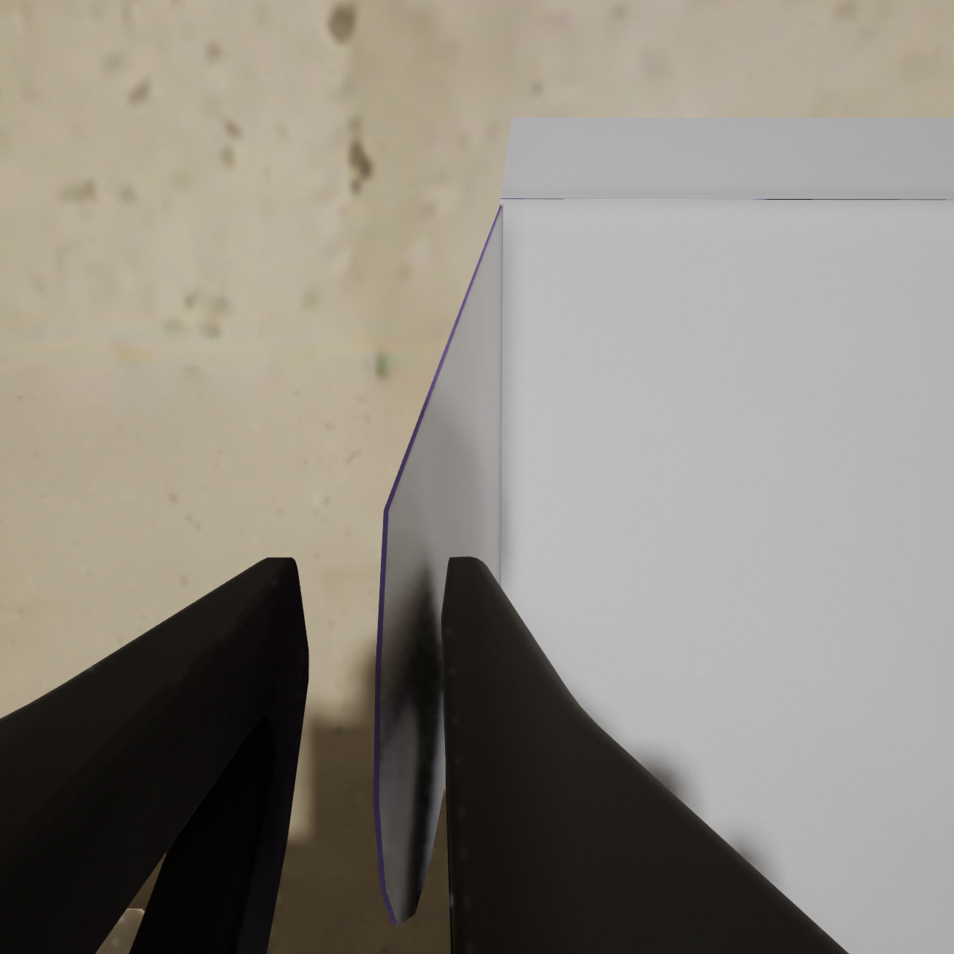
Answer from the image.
* **point (336,188) observed depth (inches):** 12.6
* **fingertip offset to point (801,7) (inches):** 5.0 to the right / 1.8 up / 11.0 forward
* **point (444,119) forward distance from tips along the gripper's axis (inches):** 10.8
* **point (336,188) lateral offset from the gripper axis (inches):** 1.7 to the left
* **in-hand camera vertical offset from the gripper's centerline to point (444,119) (inches):** 0.3 up
